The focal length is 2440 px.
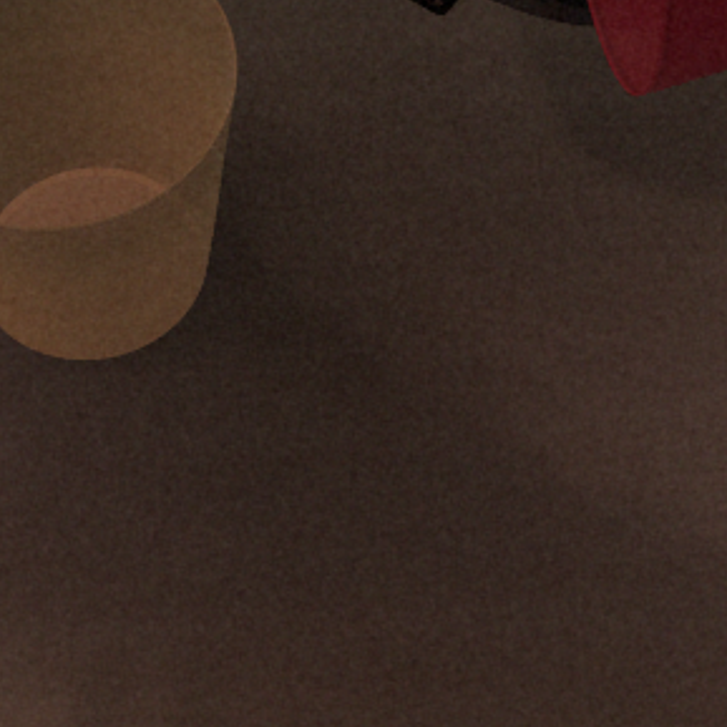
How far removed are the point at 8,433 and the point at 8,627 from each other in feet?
0.156

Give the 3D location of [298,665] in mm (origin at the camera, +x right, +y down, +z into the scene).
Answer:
(-14, 67, 545)

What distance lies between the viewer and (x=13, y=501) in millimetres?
563

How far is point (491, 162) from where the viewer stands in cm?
60.4

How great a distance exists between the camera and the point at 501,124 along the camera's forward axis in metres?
0.609

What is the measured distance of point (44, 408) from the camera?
1.882 feet

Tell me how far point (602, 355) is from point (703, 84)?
0.083 meters

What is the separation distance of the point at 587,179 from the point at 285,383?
0.093m

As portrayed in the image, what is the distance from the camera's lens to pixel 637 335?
1.908ft

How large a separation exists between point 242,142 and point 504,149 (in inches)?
2.57

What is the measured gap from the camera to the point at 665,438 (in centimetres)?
56.9

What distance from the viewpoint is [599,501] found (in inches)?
22.13

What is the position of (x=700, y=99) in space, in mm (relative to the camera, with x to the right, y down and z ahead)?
(85, -67, 612)

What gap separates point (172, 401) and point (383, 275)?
0.196ft

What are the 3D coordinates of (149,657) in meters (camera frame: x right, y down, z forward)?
(-0.047, 0.065, 0.546)

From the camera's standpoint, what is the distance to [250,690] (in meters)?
0.542

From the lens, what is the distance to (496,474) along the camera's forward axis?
565mm

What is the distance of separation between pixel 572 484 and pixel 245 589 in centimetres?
7.9
